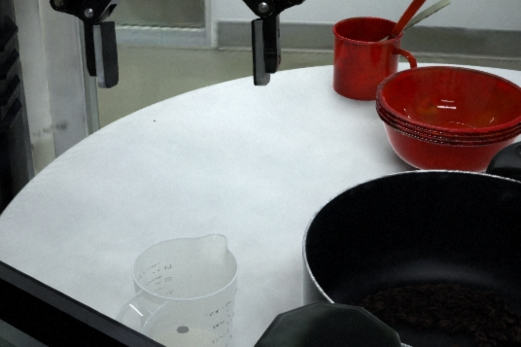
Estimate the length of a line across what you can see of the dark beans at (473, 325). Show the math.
Actual size: about 4.9 cm
Edge pixels: (440, 313), (498, 335)
Apparent size = sqrt((498 - 440)^2 + (335 - 313)^2) = 62 px
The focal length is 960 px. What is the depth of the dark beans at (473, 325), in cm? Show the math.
Depth = focal length * actual size / apparent size = 960 * 4.9 / 62 = 75.9 cm
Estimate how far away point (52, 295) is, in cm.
21.6
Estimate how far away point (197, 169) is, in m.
1.035
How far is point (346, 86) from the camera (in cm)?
117.4
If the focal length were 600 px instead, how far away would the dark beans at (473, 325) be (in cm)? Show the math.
Depth = focal length * actual size / apparent size = 600 * 4.9 / 62 = 47.4 cm
